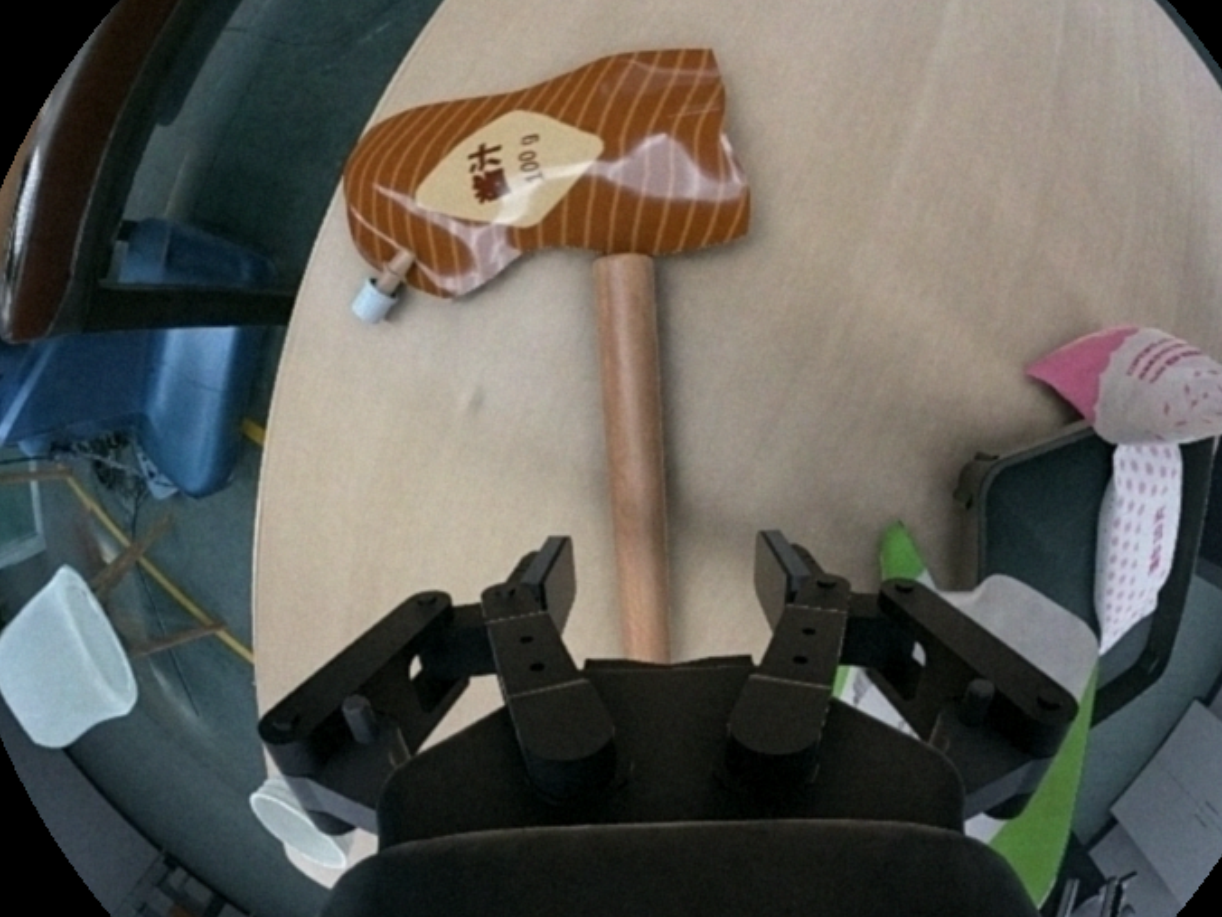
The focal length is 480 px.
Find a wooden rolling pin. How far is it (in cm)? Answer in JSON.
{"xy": [620, 411], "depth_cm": 19.5}
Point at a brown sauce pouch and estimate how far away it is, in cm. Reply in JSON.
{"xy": [469, 210], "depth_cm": 18.6}
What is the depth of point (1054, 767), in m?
0.090
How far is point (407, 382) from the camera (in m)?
0.217
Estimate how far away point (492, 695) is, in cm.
26.1
